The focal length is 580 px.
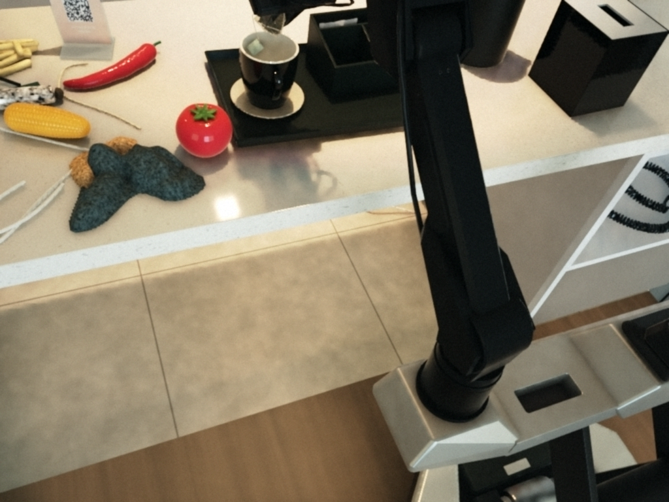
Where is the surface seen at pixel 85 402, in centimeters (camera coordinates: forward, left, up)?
(138.9, 60.0, -36.5)

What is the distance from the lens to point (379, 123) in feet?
3.003

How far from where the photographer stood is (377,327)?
162.6cm

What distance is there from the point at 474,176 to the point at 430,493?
82.6 cm

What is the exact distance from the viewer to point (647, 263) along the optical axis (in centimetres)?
155.4

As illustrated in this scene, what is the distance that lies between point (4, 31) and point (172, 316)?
81.6 cm

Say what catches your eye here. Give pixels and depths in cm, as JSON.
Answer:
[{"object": "dark grey cloth", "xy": [107, 189], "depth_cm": 75.2}, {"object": "red chili pepper", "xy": [129, 61], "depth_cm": 92.5}, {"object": "red tomato", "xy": [207, 119], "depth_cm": 80.3}, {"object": "yellow french fries", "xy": [22, 44], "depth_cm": 93.1}, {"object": "tissue box", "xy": [638, 19], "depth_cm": 96.4}]

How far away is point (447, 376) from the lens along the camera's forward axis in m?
0.628

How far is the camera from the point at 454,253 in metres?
0.571

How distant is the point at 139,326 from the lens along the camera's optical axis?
60.43 inches

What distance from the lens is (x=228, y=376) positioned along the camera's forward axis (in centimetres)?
147.8

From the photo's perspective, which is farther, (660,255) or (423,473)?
(660,255)

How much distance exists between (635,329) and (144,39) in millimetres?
907

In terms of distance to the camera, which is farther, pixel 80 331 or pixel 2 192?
pixel 80 331

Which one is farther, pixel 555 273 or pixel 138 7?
pixel 555 273

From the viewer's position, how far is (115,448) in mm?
1330

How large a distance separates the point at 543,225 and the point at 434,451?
875mm

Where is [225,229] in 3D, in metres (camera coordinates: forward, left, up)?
(0.784, 0.148, 0.029)
